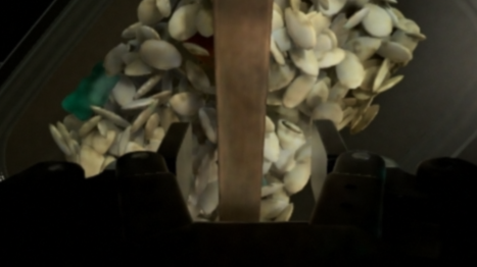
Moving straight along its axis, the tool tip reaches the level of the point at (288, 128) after 4.8 cm.
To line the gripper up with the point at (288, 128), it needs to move 1.6 cm right.
